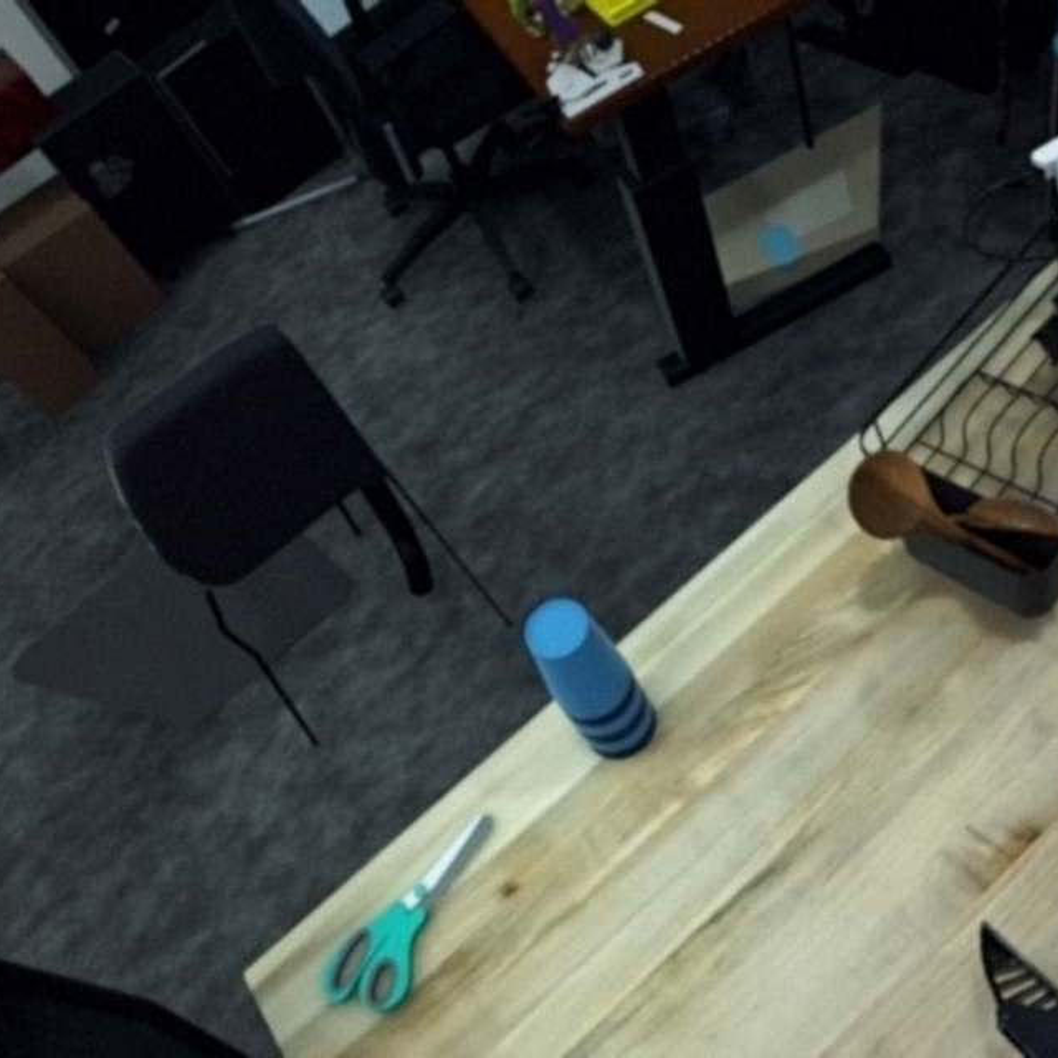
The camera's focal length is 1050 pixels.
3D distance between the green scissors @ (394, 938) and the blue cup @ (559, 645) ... 34.0 cm
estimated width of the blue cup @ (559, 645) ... 6.5 cm
